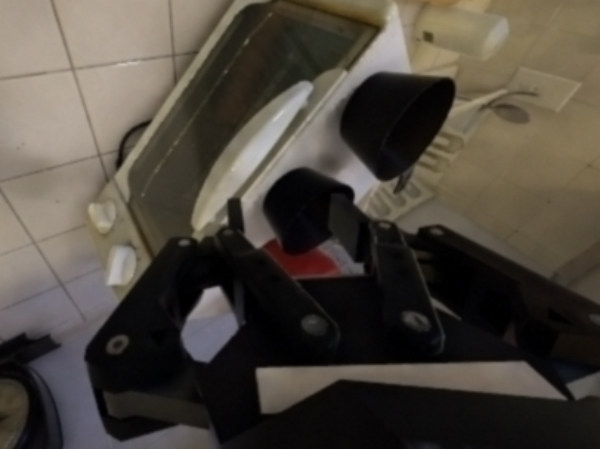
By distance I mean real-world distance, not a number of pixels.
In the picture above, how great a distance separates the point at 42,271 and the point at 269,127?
42.1 cm

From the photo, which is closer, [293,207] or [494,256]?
[494,256]

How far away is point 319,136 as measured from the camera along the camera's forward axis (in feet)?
0.793

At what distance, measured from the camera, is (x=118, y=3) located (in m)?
0.205

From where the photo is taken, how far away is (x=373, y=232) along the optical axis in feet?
0.427

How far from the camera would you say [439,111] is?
0.265 meters

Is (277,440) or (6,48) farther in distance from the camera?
(6,48)

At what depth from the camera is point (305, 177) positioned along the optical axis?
23.7cm

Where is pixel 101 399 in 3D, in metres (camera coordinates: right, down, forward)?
(-0.053, 0.044, 0.072)

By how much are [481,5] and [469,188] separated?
0.477 meters

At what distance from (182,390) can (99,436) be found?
21.40 inches

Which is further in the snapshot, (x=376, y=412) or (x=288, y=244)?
(x=288, y=244)

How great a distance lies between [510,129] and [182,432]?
970 millimetres

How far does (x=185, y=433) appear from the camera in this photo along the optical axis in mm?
478

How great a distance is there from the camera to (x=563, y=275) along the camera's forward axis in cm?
93.9

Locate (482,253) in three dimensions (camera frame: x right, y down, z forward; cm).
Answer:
(5.9, 0.6, 12.4)

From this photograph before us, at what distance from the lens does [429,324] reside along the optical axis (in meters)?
0.084
